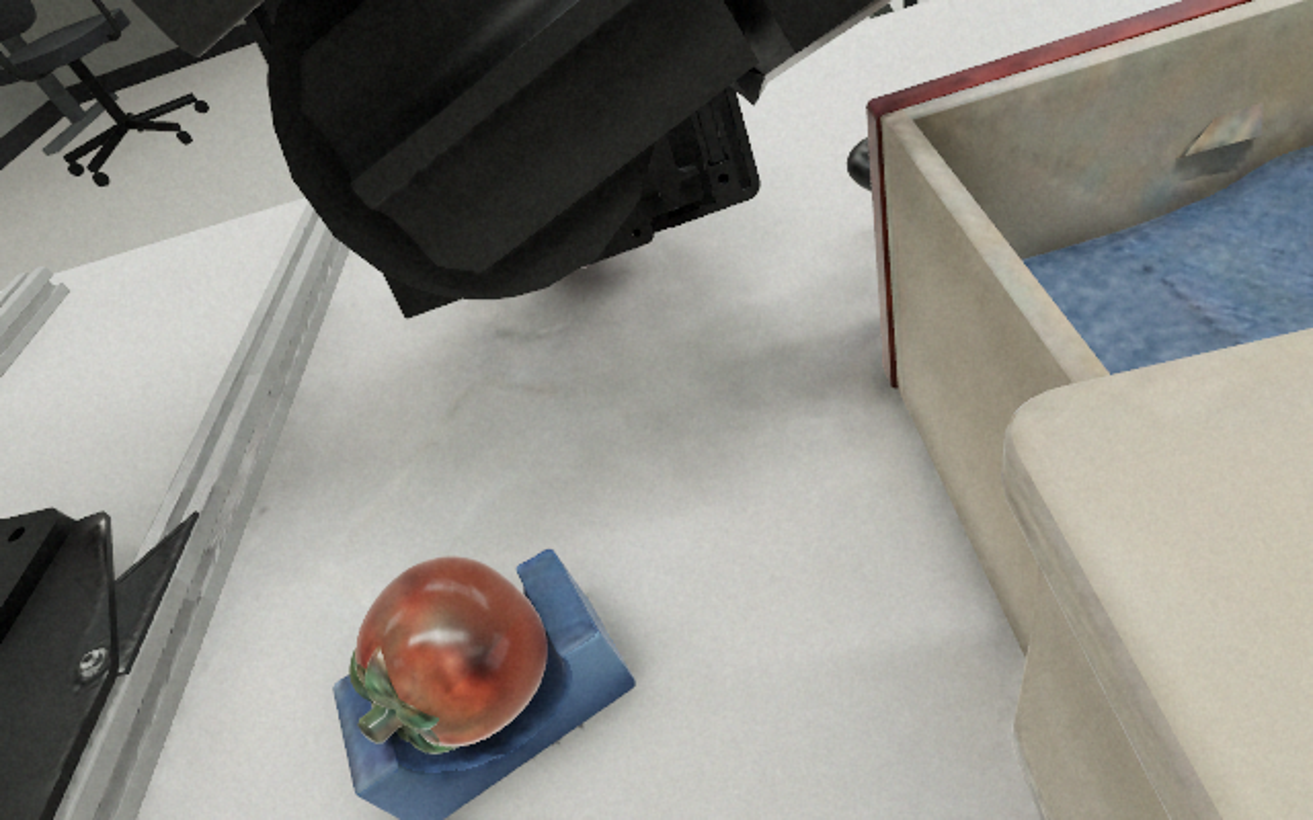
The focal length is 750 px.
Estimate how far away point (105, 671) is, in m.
0.21
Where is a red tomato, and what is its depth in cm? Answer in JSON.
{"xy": [472, 638], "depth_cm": 15.1}
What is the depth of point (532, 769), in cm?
17.9
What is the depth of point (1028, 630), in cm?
15.6
